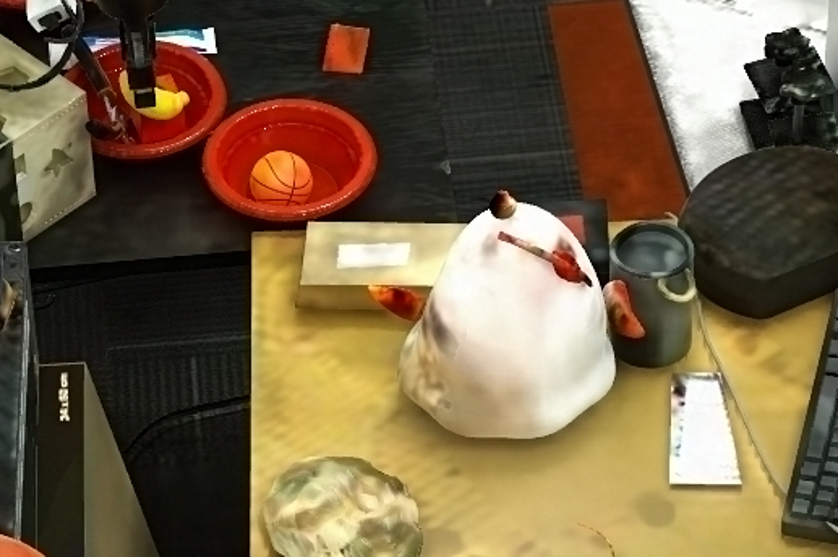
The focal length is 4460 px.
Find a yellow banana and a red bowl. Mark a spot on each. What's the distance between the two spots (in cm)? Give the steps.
Yellow banana: pixel (161, 112), depth ~ 450.1 cm
Red bowl: pixel (310, 138), depth ~ 455.1 cm
Gap in the image plane ~ 15.4 cm
Depth gap = 455.1 - 450.1 = 5.0 cm
Total distance = sqrt(gap in the image plane**2 + depth gap**2) = sqrt(15.4**2 + 5.0**2) = 16.2 cm
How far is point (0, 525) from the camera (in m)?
4.090
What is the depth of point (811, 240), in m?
4.315
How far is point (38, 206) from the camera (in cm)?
448.1
